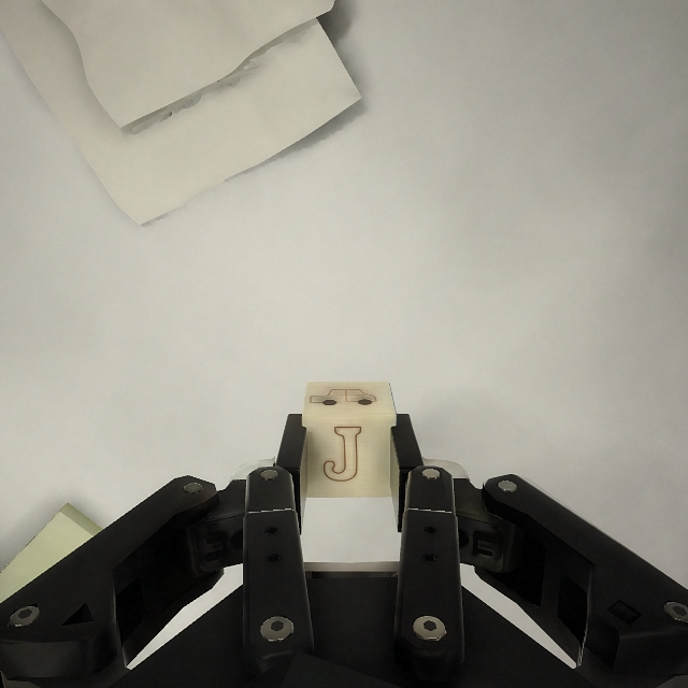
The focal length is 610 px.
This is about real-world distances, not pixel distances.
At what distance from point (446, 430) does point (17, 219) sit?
22.8 centimetres

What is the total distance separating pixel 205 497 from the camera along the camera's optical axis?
5.81 inches

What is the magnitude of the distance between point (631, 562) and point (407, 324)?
0.181m

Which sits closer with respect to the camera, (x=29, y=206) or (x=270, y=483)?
(x=270, y=483)

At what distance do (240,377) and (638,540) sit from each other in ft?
0.757

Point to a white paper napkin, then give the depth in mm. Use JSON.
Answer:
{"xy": [139, 170], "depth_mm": 272}

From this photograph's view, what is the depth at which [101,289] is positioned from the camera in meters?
0.290

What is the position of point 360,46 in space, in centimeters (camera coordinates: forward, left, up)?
(25.8, -0.7, 12.6)

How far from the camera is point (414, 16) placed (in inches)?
10.02

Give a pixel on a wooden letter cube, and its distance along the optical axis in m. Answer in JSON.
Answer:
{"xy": [342, 439], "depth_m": 0.190}

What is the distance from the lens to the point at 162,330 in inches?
11.63

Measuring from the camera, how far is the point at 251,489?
15.0 centimetres

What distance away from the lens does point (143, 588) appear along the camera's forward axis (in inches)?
5.26

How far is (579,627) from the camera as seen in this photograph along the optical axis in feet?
0.435

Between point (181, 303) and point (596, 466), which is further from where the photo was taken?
point (596, 466)

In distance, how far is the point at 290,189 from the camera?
276mm

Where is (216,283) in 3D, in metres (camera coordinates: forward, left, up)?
(0.288, 0.060, 0.029)

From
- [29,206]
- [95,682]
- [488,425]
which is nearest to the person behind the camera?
[95,682]

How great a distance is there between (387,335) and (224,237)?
0.090 m
